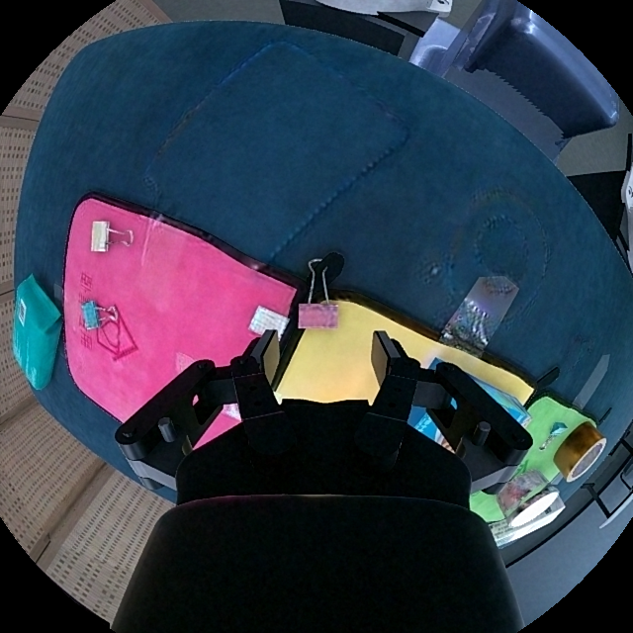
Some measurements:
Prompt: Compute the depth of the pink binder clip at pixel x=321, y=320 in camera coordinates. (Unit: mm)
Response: 201 millimetres

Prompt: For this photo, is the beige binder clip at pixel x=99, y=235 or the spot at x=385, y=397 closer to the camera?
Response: the spot at x=385, y=397

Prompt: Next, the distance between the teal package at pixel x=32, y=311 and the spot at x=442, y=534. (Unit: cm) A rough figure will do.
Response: 43 centimetres

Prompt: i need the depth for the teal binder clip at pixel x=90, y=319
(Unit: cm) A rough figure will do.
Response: 22 centimetres

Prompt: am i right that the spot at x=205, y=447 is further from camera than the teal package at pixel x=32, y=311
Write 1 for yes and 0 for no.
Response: 0

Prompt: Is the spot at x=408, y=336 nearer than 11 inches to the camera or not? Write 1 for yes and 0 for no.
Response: 1

